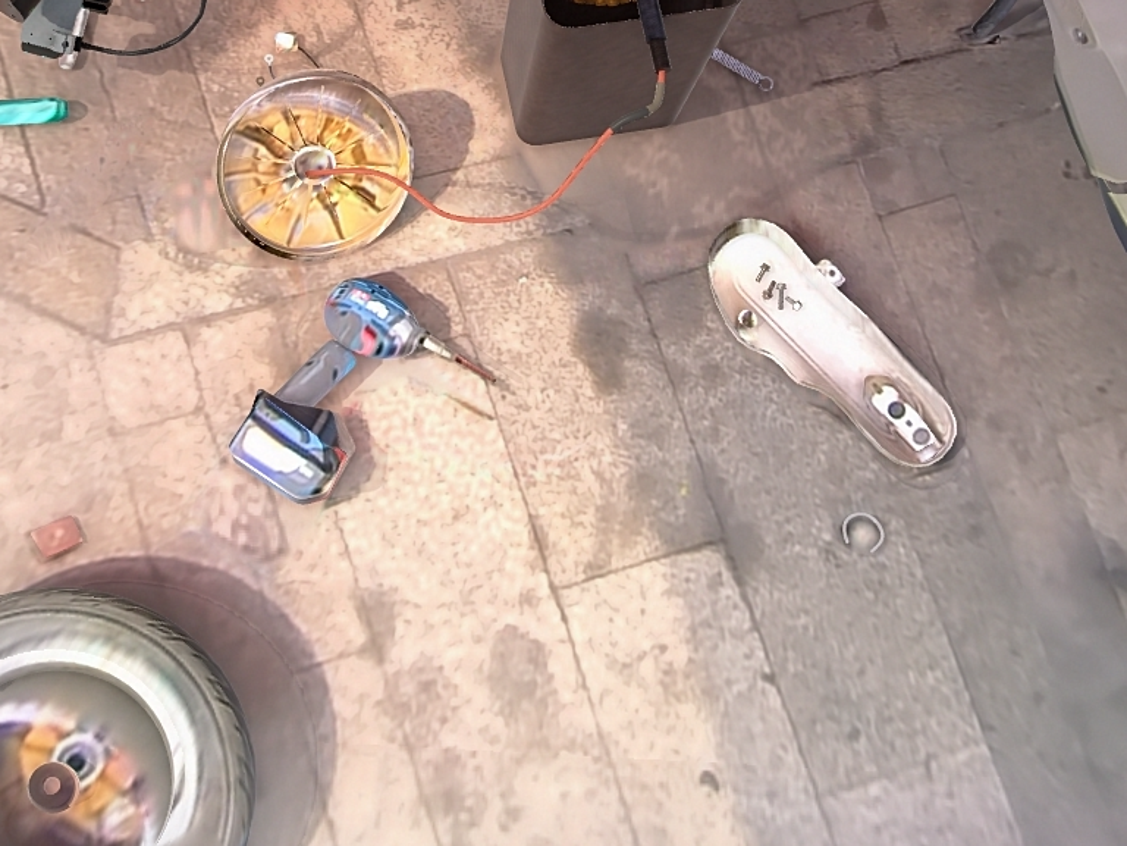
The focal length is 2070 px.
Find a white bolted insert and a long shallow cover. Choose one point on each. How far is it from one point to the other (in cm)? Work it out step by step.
White bolted insert: at (912, 434), depth ≈ 233.6 cm
Long shallow cover: at (825, 323), depth ≈ 236.7 cm
Offset in the image plane ≈ 15.7 cm
Depth offset = 236.7 − 233.6 = 3.1 cm
Distance = √(offset in the image plane² + depth offset²) = √(15.7² + 3.1²) = 16.0 cm
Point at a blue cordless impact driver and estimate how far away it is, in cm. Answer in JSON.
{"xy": [275, 425], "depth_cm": 218.6}
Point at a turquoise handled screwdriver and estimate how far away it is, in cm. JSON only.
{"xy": [47, 112], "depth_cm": 228.8}
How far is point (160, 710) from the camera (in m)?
2.08
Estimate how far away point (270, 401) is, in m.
2.22
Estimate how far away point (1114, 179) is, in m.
2.14
